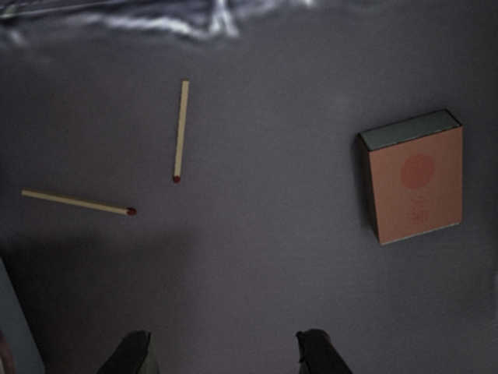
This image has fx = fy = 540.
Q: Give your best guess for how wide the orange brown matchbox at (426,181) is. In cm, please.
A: The orange brown matchbox at (426,181) is roughly 3.8 centimeters across.
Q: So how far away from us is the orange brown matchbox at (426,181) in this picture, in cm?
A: From the viewpoint of this photo, the orange brown matchbox at (426,181) is 20.6 centimeters away.
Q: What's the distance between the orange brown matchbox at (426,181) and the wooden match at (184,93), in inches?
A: In the real scene, the orange brown matchbox at (426,181) and the wooden match at (184,93) are separated by 3.8 inches, point to point.
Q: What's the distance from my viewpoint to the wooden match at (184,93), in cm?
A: From the lens, the wooden match at (184,93) is about 18.4 centimeters away.
